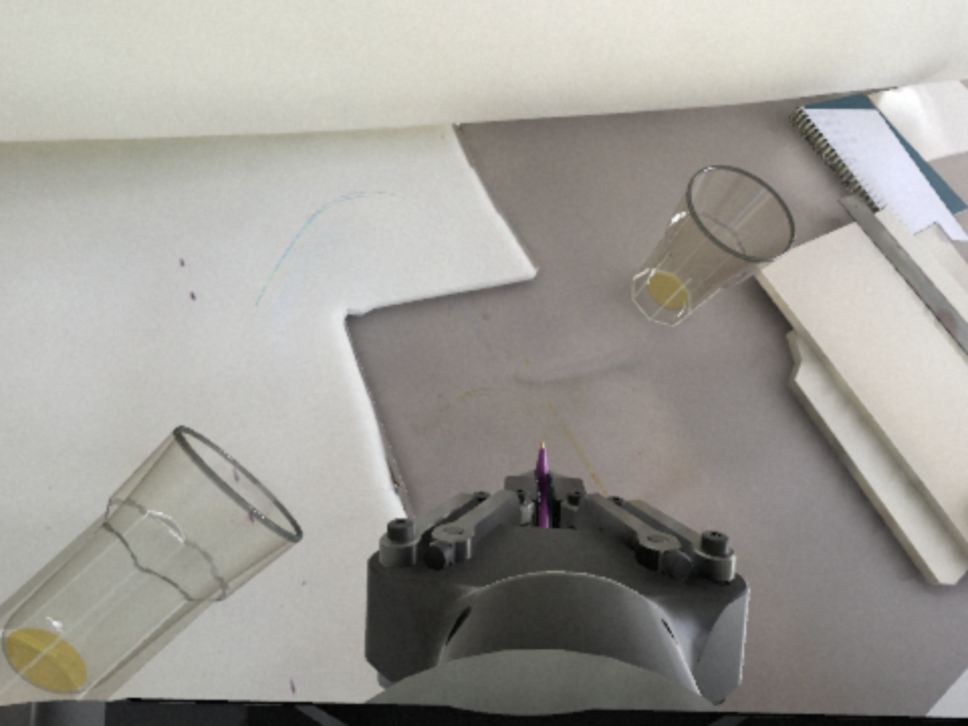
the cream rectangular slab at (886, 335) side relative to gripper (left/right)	right
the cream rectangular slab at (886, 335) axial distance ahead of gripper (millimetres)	263
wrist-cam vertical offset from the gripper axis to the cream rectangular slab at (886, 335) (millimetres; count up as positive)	+61
